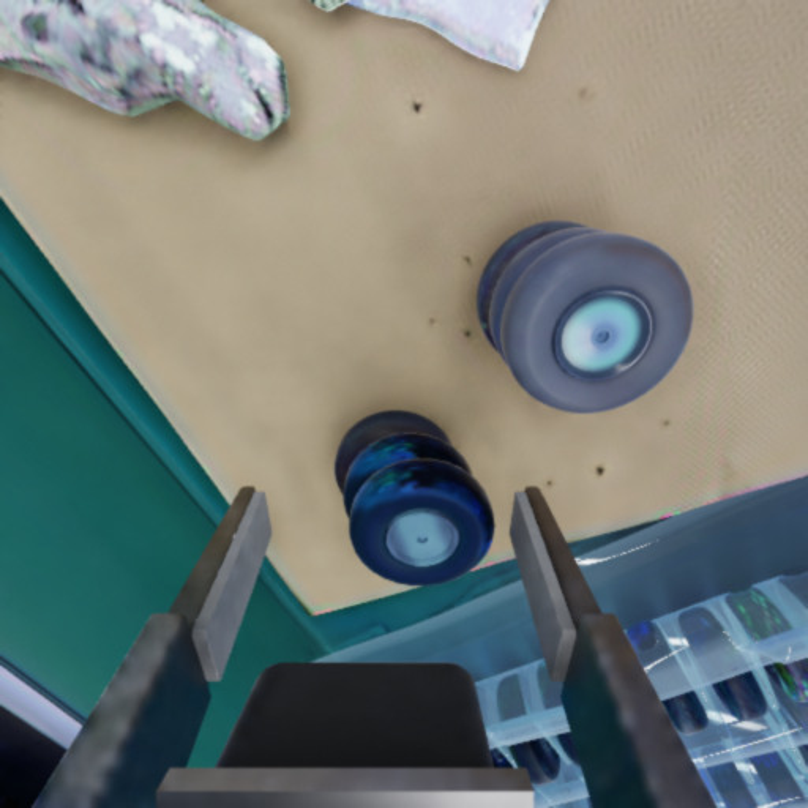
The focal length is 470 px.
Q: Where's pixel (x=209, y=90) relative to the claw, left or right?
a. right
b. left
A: b. left
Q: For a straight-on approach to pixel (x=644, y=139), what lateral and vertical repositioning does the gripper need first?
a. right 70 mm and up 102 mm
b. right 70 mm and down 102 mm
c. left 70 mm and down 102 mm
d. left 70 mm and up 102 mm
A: a. right 70 mm and up 102 mm
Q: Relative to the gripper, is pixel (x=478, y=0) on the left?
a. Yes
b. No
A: b. No
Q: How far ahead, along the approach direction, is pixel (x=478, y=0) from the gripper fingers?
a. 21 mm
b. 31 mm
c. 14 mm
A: b. 31 mm
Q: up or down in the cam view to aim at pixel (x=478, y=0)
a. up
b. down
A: a. up
